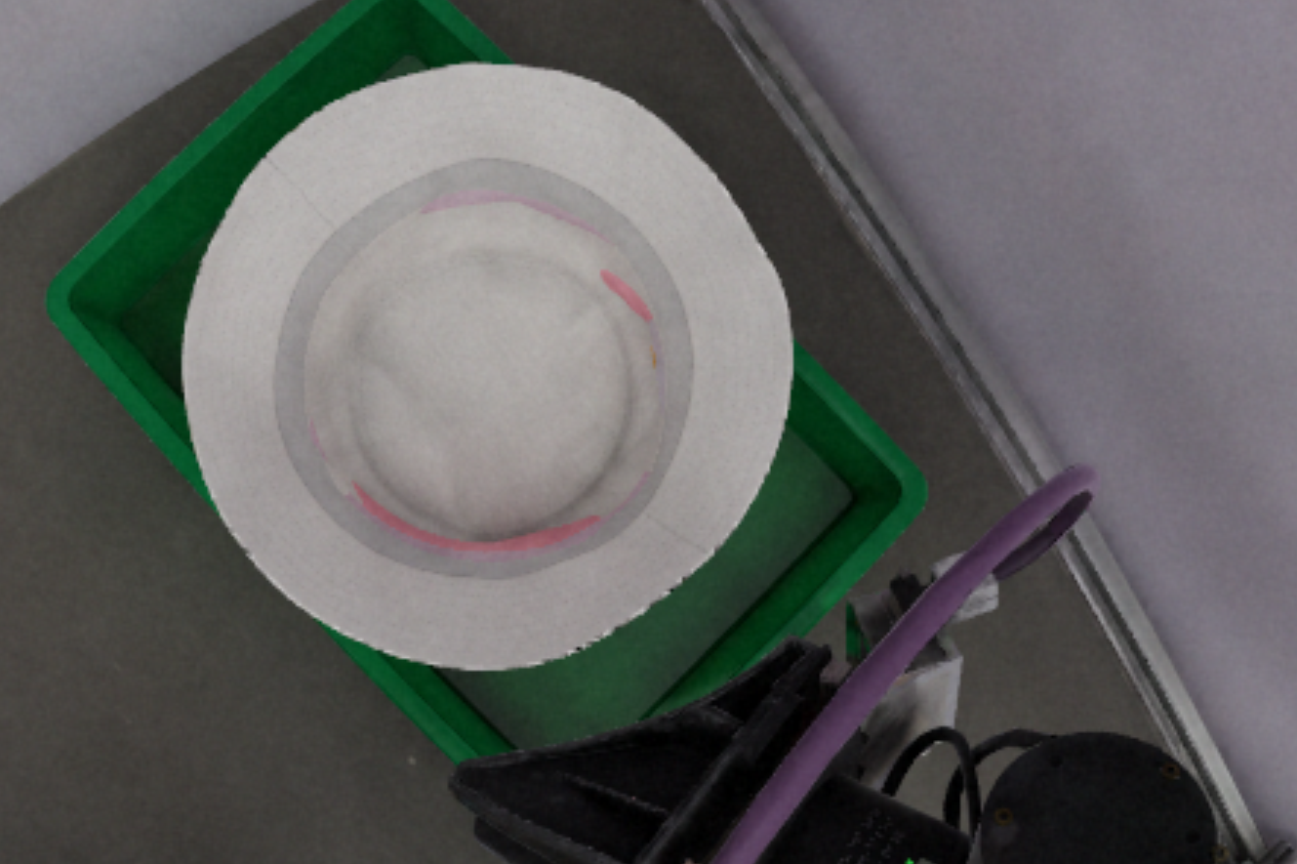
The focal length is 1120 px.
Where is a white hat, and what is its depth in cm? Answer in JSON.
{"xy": [373, 326], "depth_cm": 53.1}
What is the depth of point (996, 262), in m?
0.587
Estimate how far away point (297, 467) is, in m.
0.451
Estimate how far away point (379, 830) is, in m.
0.538
